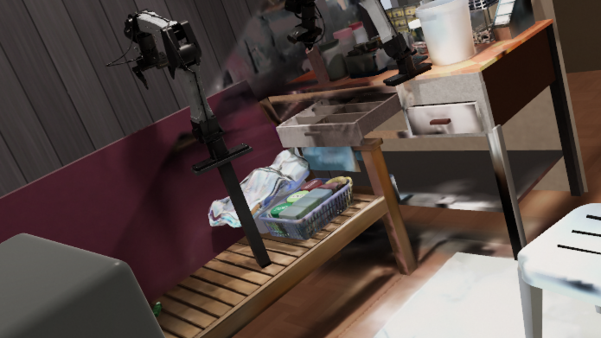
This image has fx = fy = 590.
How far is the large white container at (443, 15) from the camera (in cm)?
217.9
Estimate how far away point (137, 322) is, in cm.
107.7
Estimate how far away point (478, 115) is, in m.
2.160
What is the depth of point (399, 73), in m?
2.294
